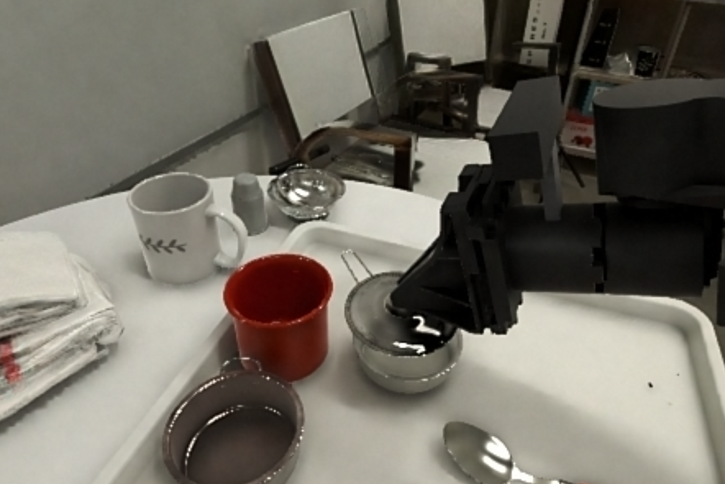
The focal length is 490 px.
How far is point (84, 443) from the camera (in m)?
0.387
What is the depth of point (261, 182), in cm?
72.3
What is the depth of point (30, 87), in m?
0.803
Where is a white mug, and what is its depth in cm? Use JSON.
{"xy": [194, 246], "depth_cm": 51.6}
